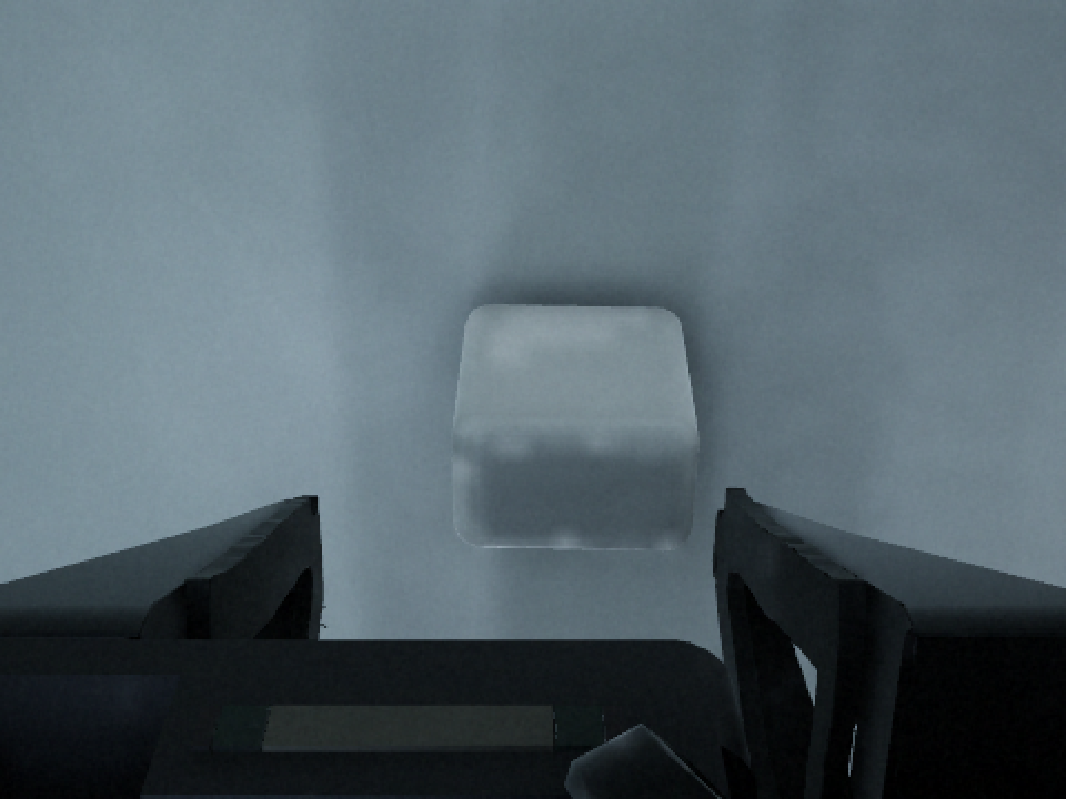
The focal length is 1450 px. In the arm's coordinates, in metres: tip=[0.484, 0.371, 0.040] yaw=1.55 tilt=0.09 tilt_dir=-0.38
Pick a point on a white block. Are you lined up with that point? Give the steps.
White block: pixel (571, 396)
Where the gripper would land: (520, 521)
Offset right in the image ~ 0.007 m
Offset up in the image ~ 0.016 m
Image right, in the arm's axes = (cos(yaw), sin(yaw)) = (cos(1.55), sin(1.55)) = (0.021, 1.000)
Image up, in the arm's axes = (-sin(yaw), cos(yaw)) = (-1.000, 0.021)
Move = offset right * image right + offset up * image up = 0.007 * (0.021, 1.000) + 0.016 * (-1.000, 0.021) = (-0.016, 0.007) m
Goal = tip + move = (0.484, 0.371) + (-0.016, 0.007) = (0.468, 0.378) m
Length of the move = sqrt((-0.016)**2 + 0.007**2) = 0.017 m
Lined up (within 0.02 m)? 0.017 < 0.02, so yes
